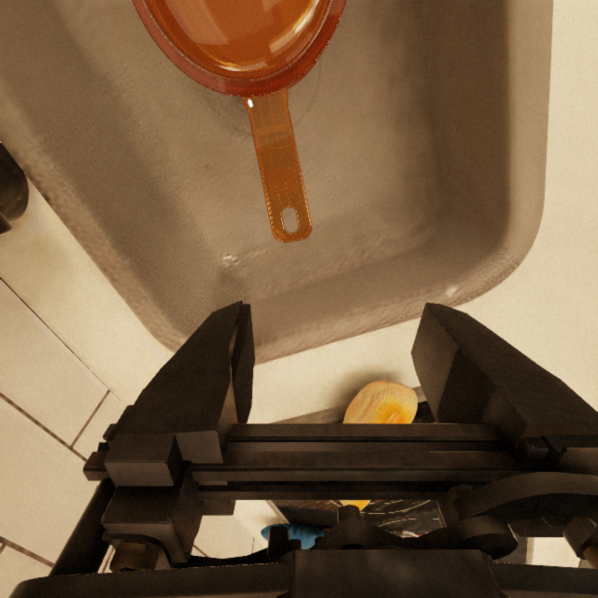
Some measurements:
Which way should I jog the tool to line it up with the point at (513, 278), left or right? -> right
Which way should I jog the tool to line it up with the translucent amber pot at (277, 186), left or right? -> left
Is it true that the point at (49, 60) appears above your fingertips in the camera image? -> yes
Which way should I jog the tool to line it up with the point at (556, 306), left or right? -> right
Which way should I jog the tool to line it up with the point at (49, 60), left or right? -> left
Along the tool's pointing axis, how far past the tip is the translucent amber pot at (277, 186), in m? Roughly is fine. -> 0.08 m
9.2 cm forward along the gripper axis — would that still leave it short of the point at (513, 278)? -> no
